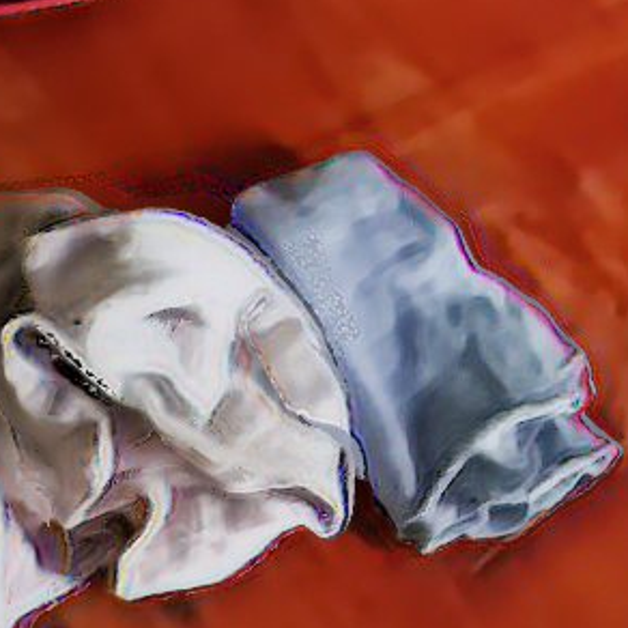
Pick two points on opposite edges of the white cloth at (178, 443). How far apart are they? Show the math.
True size ~ 11.4 cm
Edge pixels: (113, 213), (218, 584)
Apparent size = sqrt((218 - 113)**2 + (584 - 213)**2) = 386 px
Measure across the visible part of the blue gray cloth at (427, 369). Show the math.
True size ~ 15.0 cm
Edge pixels: (266, 180), (549, 513)
Apparent size = sqrt((549 - 266)**2 + (513 - 180)**2) = 437 px
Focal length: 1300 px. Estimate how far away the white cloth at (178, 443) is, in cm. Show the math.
Distance = focal length * true size / apparent size = 1300 * 11.4 / 386 = 38.4 cm
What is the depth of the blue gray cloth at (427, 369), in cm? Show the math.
Distance = focal length * true size / apparent size = 1300 * 15.0 / 437 = 44.6 cm
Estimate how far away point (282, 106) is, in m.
0.532
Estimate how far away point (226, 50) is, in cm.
54.2
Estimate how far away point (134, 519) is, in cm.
36.8
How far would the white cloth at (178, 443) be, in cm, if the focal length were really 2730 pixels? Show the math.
Distance = focal length * true size / apparent size = 2730 * 11.4 / 386 = 80.6 cm
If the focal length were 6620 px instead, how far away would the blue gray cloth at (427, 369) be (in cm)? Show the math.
Distance = focal length * true size / apparent size = 6620 * 15.0 / 437 = 227.2 cm
